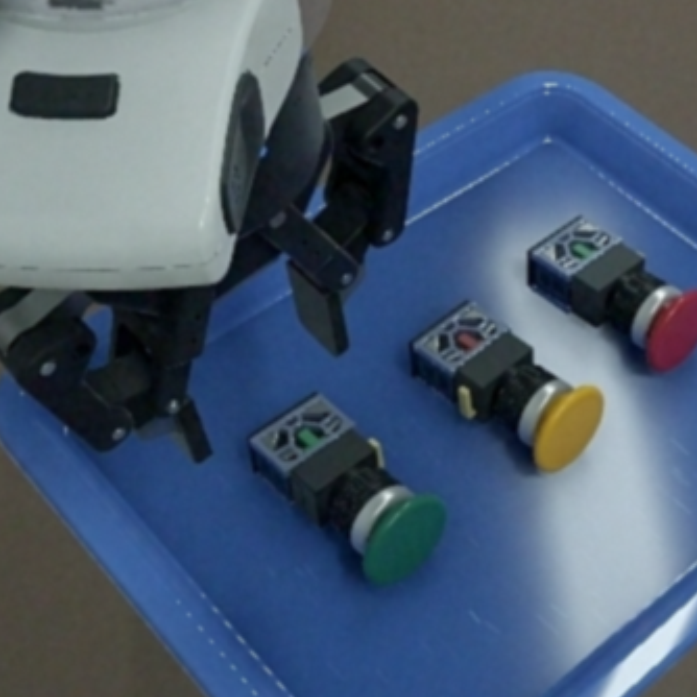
Give an estimate of the distance between the yellow push button at (499, 380) and the green push button at (314, 464).
Answer: 0.084 m
Looking at this photo, is the yellow push button at (499, 380) or the spot at (253, 201) farther from where the picture was taken?
Answer: The yellow push button at (499, 380)
Which sits in front relative to the camera, the spot at (182, 357) or the spot at (259, 612)?
Answer: The spot at (182, 357)
what depth is the red push button at (574, 270) at
Answer: 0.601 m
Say how far the spot at (259, 612) is from the spot at (182, 357).
Answer: 0.155 m
How far into the scene is the green push button at (314, 464), counting from the camera?
Answer: 0.538 m
